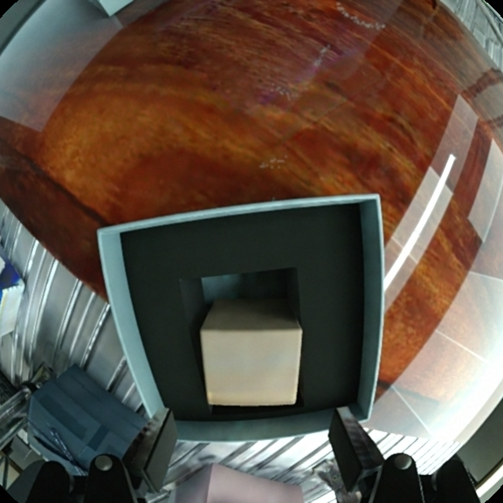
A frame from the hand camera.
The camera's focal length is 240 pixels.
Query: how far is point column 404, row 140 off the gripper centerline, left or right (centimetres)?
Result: Taken left-right from the claw, point column 404, row 140 is located 14.1 cm to the right.
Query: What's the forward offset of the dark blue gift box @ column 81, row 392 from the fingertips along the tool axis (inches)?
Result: Only counting the approach direction, the dark blue gift box @ column 81, row 392 is forward of the fingertip plane by 2.7 in.
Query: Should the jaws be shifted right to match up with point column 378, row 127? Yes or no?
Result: yes
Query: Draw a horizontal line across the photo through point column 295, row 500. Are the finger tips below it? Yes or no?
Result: No.
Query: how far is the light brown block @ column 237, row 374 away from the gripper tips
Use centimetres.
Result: The straight-line distance between the gripper tips and the light brown block @ column 237, row 374 is 3.4 cm.
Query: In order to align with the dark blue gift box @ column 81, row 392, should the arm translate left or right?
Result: The side of the gripper that the dark blue gift box @ column 81, row 392 is on is the left.
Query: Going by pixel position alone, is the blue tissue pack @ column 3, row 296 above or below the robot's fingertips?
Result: The blue tissue pack @ column 3, row 296 appears above the robot's fingertips in the 2D image.
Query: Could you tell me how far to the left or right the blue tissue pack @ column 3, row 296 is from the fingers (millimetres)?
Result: The lateral offset of the blue tissue pack @ column 3, row 296 from the gripper fingertips is 268 mm to the left.
